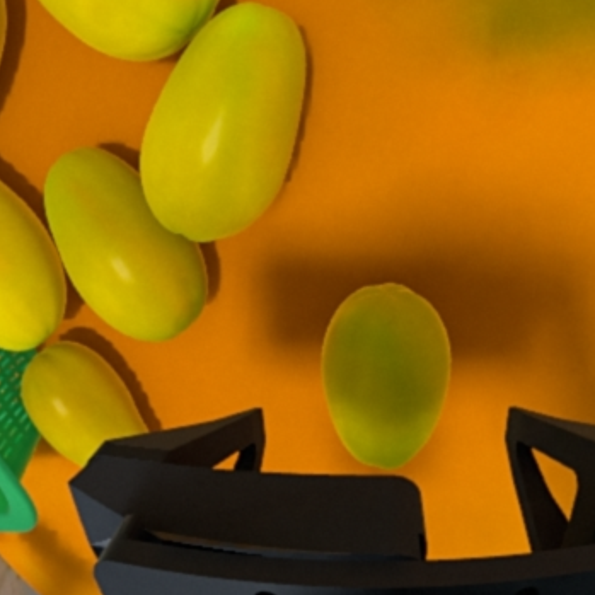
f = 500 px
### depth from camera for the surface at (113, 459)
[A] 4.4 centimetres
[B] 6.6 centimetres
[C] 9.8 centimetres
C

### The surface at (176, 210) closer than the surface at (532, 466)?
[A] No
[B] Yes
A

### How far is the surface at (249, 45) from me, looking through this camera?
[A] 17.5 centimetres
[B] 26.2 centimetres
A

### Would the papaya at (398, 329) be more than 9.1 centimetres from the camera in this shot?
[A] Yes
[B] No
A

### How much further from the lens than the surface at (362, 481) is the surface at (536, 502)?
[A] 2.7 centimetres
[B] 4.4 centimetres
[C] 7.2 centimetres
B

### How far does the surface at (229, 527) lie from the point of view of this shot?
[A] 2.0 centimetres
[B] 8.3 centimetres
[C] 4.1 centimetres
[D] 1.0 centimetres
B

